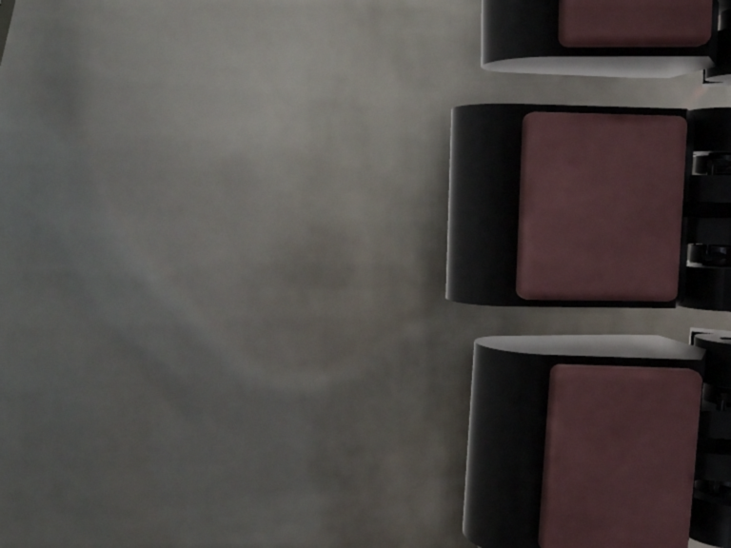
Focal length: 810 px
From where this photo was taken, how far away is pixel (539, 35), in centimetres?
I'd estimate 9.7 cm.

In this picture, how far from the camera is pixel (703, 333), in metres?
Estimated at 0.119 m.

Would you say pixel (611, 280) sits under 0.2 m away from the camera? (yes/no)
Yes.

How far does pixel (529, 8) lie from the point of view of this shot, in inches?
Maybe 3.8 in.

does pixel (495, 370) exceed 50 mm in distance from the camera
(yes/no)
Yes.

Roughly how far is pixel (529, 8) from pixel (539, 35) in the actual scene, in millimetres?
Straight line: 3 mm.

